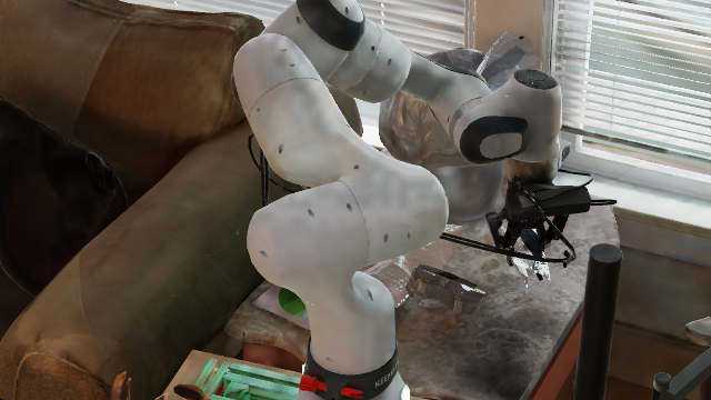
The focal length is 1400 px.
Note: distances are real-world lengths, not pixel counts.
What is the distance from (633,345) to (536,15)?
2.605ft

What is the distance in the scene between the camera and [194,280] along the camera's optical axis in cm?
232.8

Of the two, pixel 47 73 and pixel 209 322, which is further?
pixel 47 73

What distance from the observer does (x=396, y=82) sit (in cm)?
203.4

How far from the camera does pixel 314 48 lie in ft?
6.093

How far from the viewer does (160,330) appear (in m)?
2.246

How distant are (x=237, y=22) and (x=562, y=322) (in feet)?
2.729

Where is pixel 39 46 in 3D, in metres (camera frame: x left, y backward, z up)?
(0.627, -2.776, 0.305)

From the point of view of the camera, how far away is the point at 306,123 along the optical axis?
171.9 centimetres

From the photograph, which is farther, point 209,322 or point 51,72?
point 51,72

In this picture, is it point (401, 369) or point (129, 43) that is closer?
point (401, 369)

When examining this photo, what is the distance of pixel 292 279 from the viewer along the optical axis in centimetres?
164.8

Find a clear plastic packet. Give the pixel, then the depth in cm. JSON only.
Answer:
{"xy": [448, 282], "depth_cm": 240.5}

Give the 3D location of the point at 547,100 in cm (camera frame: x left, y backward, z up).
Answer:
(-29.4, -214.5, 15.2)

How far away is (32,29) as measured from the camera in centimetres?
278.4

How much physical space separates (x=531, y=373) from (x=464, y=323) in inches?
6.48

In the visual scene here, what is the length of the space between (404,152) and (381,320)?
803 millimetres

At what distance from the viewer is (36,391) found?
222.3 centimetres
